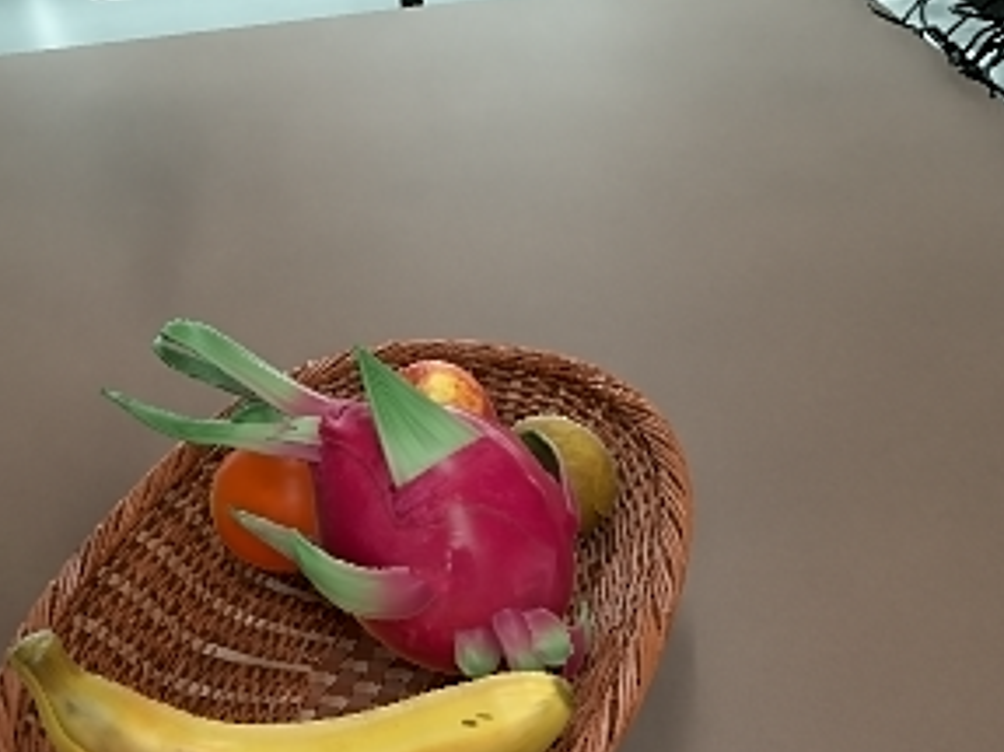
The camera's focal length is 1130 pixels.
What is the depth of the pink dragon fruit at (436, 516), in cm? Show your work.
Actual size ≈ 20.2 cm
Endpoints: (198, 322), (590, 643)
Size in the image = √((590 - 198)² + (643 - 322)²) = 507 px
Distance from the camera = focal length × actual size / size in the image = 1130 × 20.2 / 507 = 45.0 cm
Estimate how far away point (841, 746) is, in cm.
45.6
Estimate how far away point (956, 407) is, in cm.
62.5
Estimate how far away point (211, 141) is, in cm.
100.8
